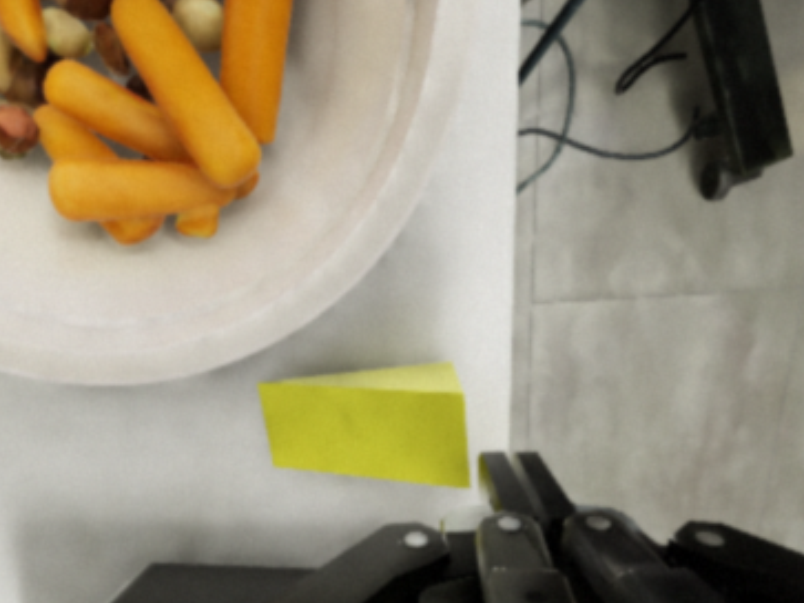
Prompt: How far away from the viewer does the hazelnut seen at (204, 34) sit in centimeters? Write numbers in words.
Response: Fifteen centimetres.

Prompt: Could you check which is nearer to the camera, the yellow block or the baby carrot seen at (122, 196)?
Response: The baby carrot.

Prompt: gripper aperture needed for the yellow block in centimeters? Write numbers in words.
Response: Three centimetres.

